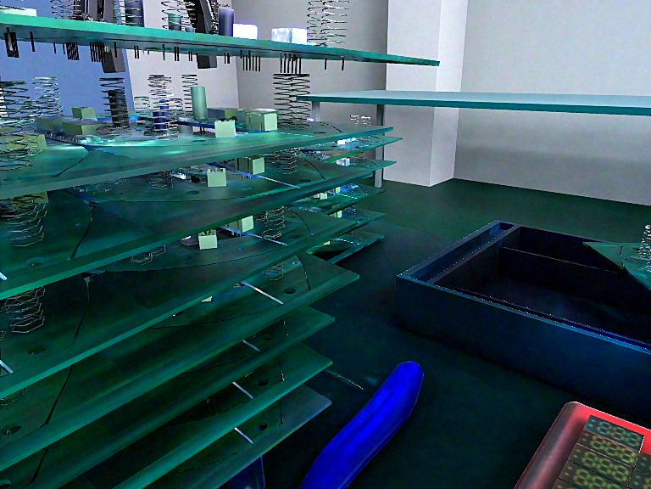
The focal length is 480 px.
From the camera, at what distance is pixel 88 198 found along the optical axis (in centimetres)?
16.1

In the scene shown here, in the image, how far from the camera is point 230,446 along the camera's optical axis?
187mm

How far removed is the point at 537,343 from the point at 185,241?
0.19 m

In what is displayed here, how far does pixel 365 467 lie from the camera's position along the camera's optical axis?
20.2 centimetres

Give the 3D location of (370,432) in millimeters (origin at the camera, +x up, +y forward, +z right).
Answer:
(-81, 206, 19)

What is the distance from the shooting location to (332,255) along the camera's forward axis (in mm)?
434

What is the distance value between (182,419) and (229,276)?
2.43 inches

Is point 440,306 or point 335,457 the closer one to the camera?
point 335,457

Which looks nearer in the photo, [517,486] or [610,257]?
[517,486]

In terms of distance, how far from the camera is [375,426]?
210mm

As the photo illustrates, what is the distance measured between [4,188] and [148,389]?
2.70 inches

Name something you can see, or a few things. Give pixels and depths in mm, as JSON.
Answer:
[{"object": "green circuit board panel", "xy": [627, 260], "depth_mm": 291}, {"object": "blue handled pliers", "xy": [367, 431], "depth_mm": 207}, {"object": "stacked board panel", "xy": [56, 154], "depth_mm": 135}]

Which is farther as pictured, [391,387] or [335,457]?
[391,387]

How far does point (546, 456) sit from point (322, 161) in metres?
0.15

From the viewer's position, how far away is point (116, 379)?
140 millimetres

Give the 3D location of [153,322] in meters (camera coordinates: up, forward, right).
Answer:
(-0.022, 0.133, -0.048)

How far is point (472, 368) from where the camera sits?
26.8cm

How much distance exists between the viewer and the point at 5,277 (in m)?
0.11
